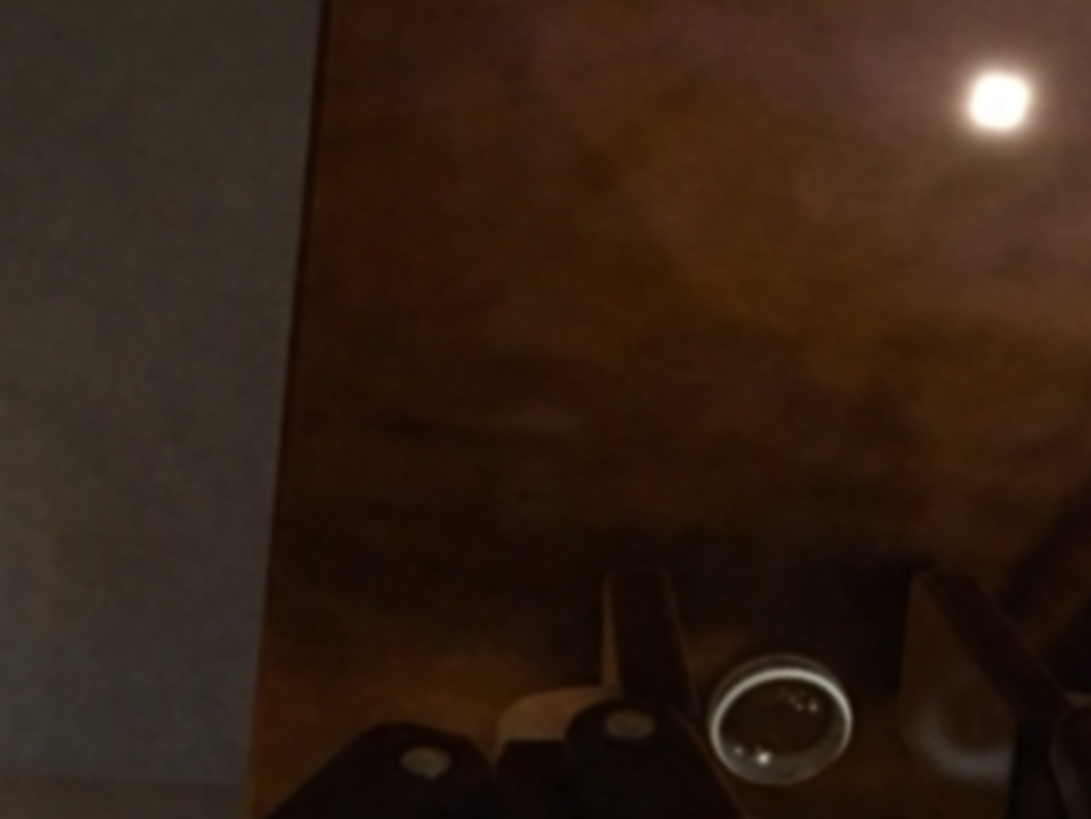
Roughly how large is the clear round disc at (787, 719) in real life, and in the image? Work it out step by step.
True size ≈ 1.8 cm
Opposite edges: (706, 719), (851, 719)
Apparent size = 851 - 706 = 145 px
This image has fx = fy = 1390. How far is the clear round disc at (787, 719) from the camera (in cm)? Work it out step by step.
Distance from the camera = focal length · true size / apparent size = 1390 · 1.8 / 145 = 17.3 cm
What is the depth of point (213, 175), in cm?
93.5
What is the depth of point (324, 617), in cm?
17.6
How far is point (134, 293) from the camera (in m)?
0.968
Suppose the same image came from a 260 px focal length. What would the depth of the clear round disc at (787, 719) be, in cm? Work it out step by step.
Distance from the camera = focal length · true size / apparent size = 260 · 1.8 / 145 = 3.2 cm
